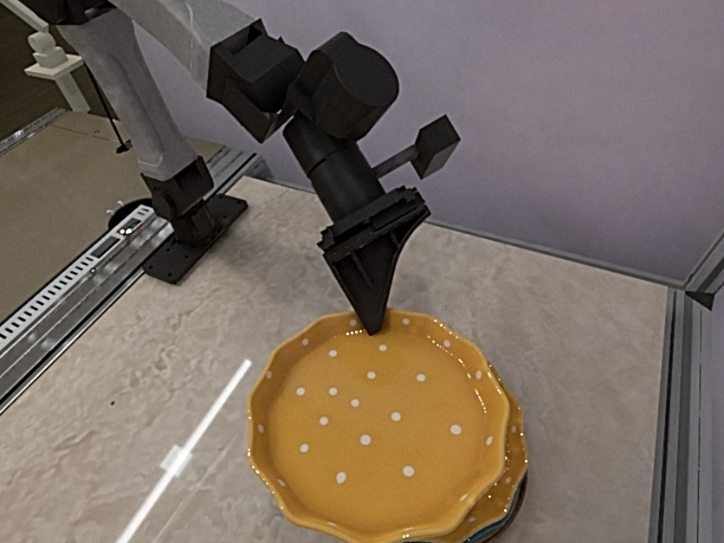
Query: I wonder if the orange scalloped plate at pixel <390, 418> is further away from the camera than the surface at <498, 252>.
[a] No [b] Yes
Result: a
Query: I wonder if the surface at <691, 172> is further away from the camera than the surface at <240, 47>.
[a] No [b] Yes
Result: b
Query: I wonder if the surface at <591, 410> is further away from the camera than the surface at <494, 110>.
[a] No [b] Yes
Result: a
